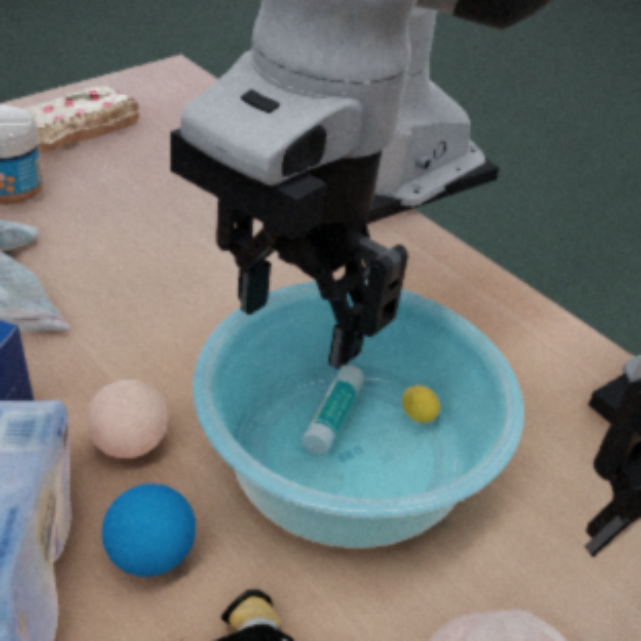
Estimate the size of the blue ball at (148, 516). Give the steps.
True size ≈ 6.2 cm
Edge pixels: (148, 483), (148, 577)
Size in pixels = 577 − 483 = 94 px
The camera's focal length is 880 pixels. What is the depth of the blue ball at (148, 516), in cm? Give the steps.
Depth = focal length × true size ÷ size in pixels = 880 × 6.2 ÷ 94 = 58.0 cm
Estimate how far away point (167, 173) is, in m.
1.007
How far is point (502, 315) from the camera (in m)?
0.889
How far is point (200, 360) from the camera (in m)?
0.656
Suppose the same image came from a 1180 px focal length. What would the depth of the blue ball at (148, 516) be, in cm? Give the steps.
Depth = focal length × true size ÷ size in pixels = 1180 × 6.2 ÷ 94 = 77.8 cm
